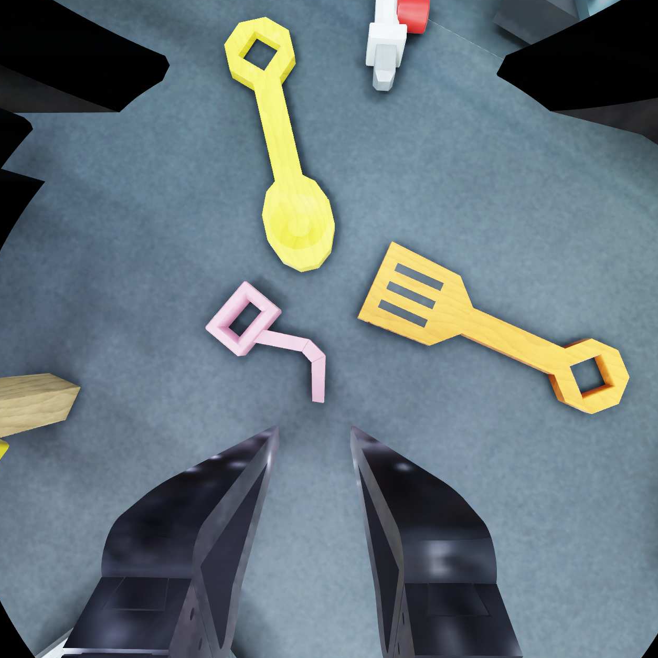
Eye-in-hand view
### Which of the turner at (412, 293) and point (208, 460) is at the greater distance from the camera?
The turner at (412, 293), by depth.

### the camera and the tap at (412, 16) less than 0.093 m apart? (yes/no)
no

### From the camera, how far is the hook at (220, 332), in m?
The hook at (220, 332) sits about 0.168 m away.

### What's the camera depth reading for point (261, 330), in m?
Approximately 0.169 m.

